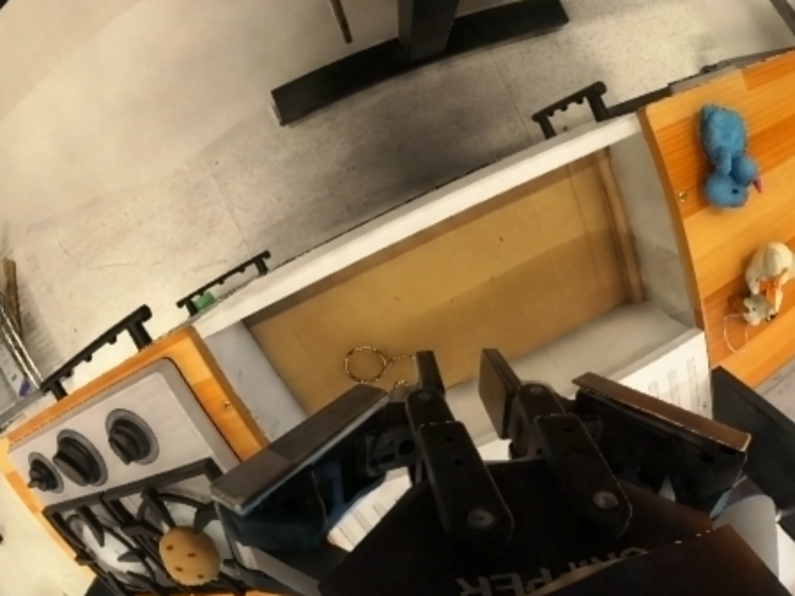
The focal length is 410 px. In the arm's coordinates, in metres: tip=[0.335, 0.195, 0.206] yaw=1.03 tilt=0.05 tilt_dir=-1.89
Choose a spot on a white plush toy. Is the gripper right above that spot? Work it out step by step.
White plush toy: pixel (772, 266)
Spot straight below the gripper: (430, 280)
Error right in the image ≈ 0.225 m
Error up in the image ≈ 0.039 m
Image right, in the arm's axes = (cos(yaw), sin(yaw)) = (cos(1.03), sin(1.03)) = (0.515, 0.857)
Image up, in the arm's axes = (-sin(yaw), cos(yaw)) = (-0.857, 0.515)
Move = error right × image right + error up × image up = 0.225 × (0.515, 0.857) + 0.039 × (-0.857, 0.515) = (0.082, 0.213) m
Target = tip + move = (0.335, 0.195) + (0.082, 0.213) = (0.417, 0.408) m
Distance to move = √(0.082² + 0.213²) = 0.228 m
Lined up (within 0.02 m)? 0.228 ≥ 0.02, so no
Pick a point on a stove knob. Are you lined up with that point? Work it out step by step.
Stove knob: pixel (69, 466)
Spot straight below the gripper: (430, 280)
Error right in the image ≈ -0.293 m
Error up in the image ≈ -0.124 m
Image right, in the arm's axes = (cos(yaw), sin(yaw)) = (cos(1.03), sin(1.03)) = (0.515, 0.857)
Image up, in the arm's axes = (-sin(yaw), cos(yaw)) = (-0.857, 0.515)
Move = error right × image right + error up × image up = -0.293 × (0.515, 0.857) + (-0.124) × (-0.857, 0.515) = (-0.045, -0.315) m
Target = tip + move = (0.335, 0.195) + (-0.045, -0.315) = (0.290, -0.120) m
Distance to move = √((-0.045)² + (-0.315)²) = 0.318 m
Lined up (within 0.02 m)? 0.318 ≥ 0.02, so no
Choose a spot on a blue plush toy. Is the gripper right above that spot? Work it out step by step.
Blue plush toy: pixel (725, 142)
Spot straight below the gripper: (430, 280)
Error right in the image ≈ 0.181 m
Error up in the image ≈ 0.113 m
Image right, in the arm's axes = (cos(yaw), sin(yaw)) = (cos(1.03), sin(1.03)) = (0.515, 0.857)
Image up, in the arm's axes = (-sin(yaw), cos(yaw)) = (-0.857, 0.515)
Move = error right × image right + error up × image up = 0.181 × (0.515, 0.857) + 0.113 × (-0.857, 0.515) = (-0.004, 0.213) m
Target = tip + move = (0.335, 0.195) + (-0.004, 0.213) = (0.331, 0.408) m
Distance to move = √((-0.004)² + 0.213²) = 0.213 m
Lined up (within 0.02 m)? 0.213 ≥ 0.02, so no
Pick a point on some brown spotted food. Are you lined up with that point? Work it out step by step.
Brown spotted food: pixel (179, 556)
Spot straight below the gripper: (430, 280)
Error right in the image ≈ -0.187 m
Error up in the image ≈ -0.175 m
Image right, in the arm's axes = (cos(yaw), sin(yaw)) = (cos(1.03), sin(1.03)) = (0.515, 0.857)
Image up, in the arm's axes = (-sin(yaw), cos(yaw)) = (-0.857, 0.515)
Move = error right × image right + error up × image up = -0.187 × (0.515, 0.857) + (-0.175) × (-0.857, 0.515) = (0.054, -0.250) m
Target = tip + move = (0.335, 0.195) + (0.054, -0.250) = (0.389, -0.055) m
Distance to move = √(0.054² + (-0.250)²) = 0.256 m
Lined up (within 0.02 m)? 0.256 ≥ 0.02, so no
